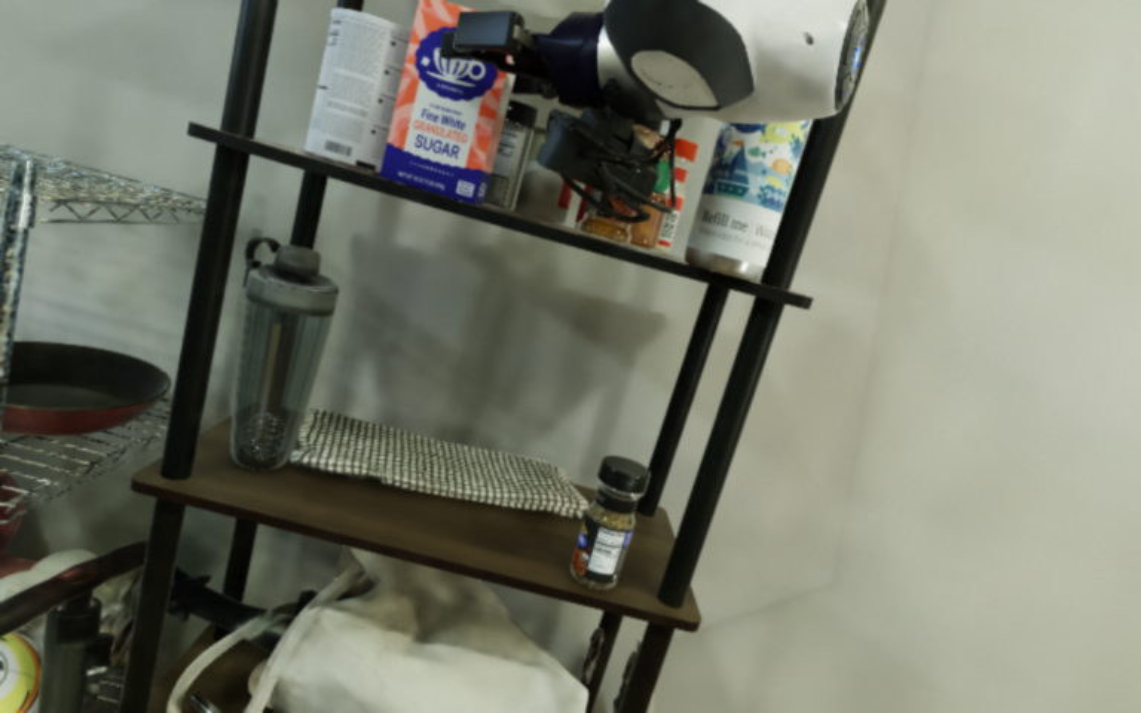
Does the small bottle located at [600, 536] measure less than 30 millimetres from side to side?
no
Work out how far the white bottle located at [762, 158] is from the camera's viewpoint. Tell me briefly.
Depth: 606 millimetres.
